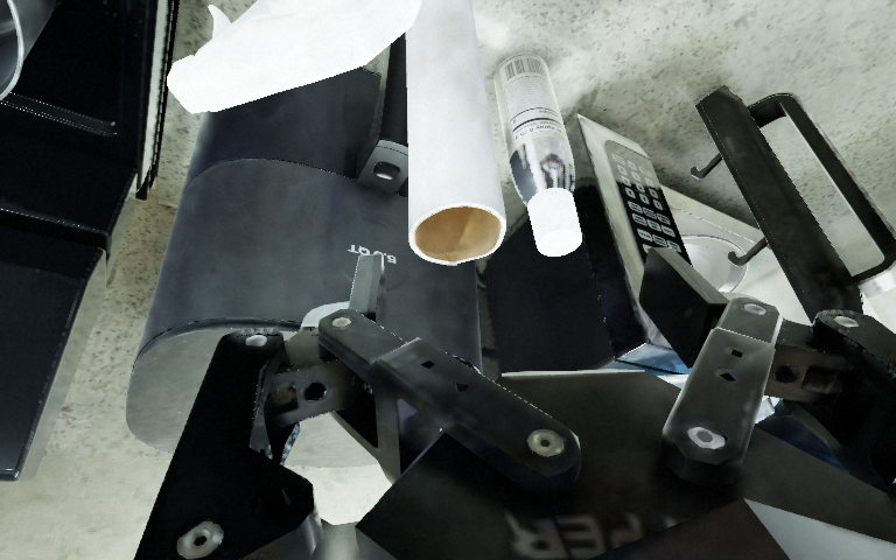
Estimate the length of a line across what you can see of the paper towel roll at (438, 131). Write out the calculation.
Physical size: about 4.6 cm
Edge pixels: (408, 132), (492, 131)
Size in the image = sqrt((492 - 408)^2 + (132 - 131)^2) = 84 px
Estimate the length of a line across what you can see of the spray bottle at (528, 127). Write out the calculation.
Physical size: about 5.2 cm
Edge pixels: (502, 134), (562, 119)
Size in the image = sqrt((562 - 502)^2 + (134 - 119)^2) = 62 px
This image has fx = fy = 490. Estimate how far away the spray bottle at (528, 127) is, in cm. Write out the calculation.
Depth = focal length * physical size / size in the image = 490 * 5.2 / 62 = 41.1 cm
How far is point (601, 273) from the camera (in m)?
0.41
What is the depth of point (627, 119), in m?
0.54
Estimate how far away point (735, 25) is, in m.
0.45
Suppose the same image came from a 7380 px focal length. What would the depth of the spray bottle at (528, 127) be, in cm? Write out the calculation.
Depth = focal length * physical size / size in the image = 7380 * 5.2 / 62 = 619.0 cm
